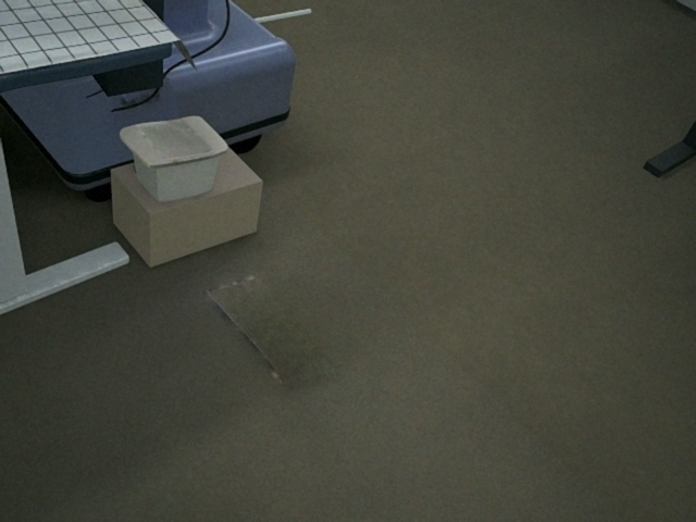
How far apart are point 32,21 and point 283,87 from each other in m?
0.931

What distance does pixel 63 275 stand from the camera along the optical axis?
69.89 inches

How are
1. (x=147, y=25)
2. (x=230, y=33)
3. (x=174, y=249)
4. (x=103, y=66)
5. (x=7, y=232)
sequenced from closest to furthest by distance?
(x=103, y=66) < (x=147, y=25) < (x=7, y=232) < (x=174, y=249) < (x=230, y=33)

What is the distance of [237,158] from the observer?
197.0 centimetres

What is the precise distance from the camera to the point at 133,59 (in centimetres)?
126.4

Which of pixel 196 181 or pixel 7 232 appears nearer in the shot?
pixel 7 232

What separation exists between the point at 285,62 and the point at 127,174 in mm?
563

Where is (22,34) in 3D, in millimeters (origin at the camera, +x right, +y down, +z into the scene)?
(-556, -387, 1228)

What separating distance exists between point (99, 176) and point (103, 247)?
7.21 inches

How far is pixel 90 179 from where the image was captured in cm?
184.7

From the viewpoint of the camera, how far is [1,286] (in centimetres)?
164.9

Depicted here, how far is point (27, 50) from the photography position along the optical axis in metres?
1.197

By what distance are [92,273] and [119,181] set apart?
243mm

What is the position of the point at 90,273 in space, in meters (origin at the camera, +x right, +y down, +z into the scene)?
(-0.646, 0.031, 1.805)

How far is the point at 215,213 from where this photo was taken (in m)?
1.898

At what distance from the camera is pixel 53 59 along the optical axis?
1.194 meters

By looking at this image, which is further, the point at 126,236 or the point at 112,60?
the point at 126,236
